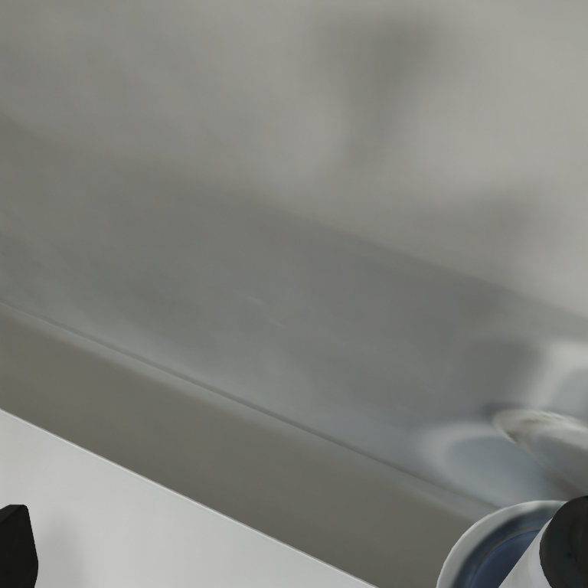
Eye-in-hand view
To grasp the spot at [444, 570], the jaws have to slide right.
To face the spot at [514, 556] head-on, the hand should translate 10.5 centimetres to the right and 17.4 centimetres down.
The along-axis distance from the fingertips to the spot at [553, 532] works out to 8.4 centimetres.
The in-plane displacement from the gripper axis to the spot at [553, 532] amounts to 7.9 centimetres to the right and 7.5 centimetres down.
